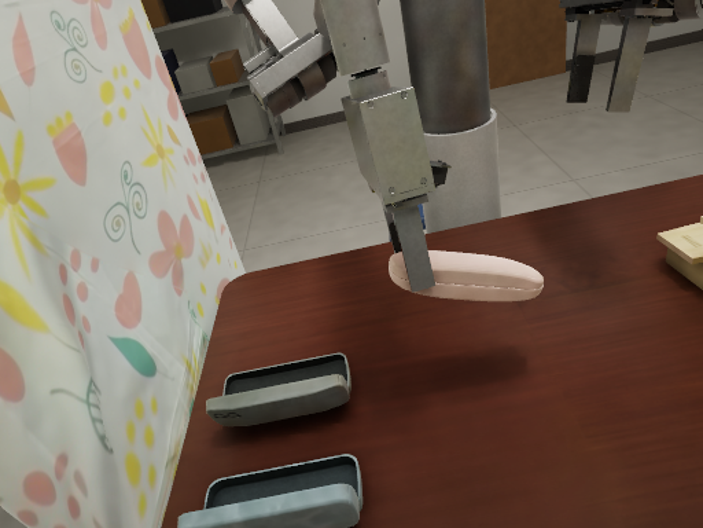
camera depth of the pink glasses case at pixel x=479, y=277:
50.6 centimetres
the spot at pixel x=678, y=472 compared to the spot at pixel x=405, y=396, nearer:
The spot at pixel x=678, y=472
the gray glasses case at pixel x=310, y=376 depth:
66.1 centimetres
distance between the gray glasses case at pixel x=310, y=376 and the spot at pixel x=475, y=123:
54.3 centimetres
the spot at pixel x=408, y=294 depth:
77.9 centimetres
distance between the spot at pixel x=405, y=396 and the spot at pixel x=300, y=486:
16.0 centimetres
